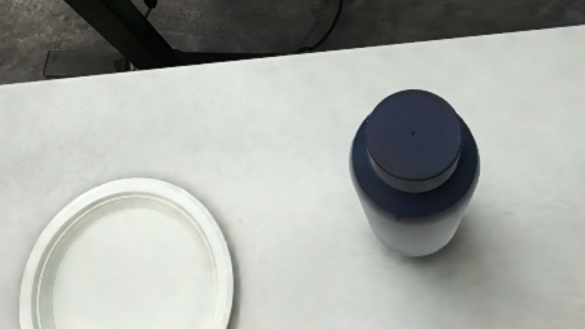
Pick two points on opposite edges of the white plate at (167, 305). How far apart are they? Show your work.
Physical size ≈ 17.9 cm
Opposite edges: (19, 297), (233, 297)
Size in the image = 233 - 19 = 214 px
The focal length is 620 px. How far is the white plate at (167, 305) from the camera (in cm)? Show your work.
Distance from the camera = focal length · physical size / size in the image = 620 · 17.9 / 214 = 51.9 cm
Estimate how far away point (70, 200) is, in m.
0.55
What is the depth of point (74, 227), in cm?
52.9
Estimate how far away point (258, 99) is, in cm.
55.4
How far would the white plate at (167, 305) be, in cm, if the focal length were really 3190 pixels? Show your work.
Distance from the camera = focal length · physical size / size in the image = 3190 · 17.9 / 214 = 266.8 cm
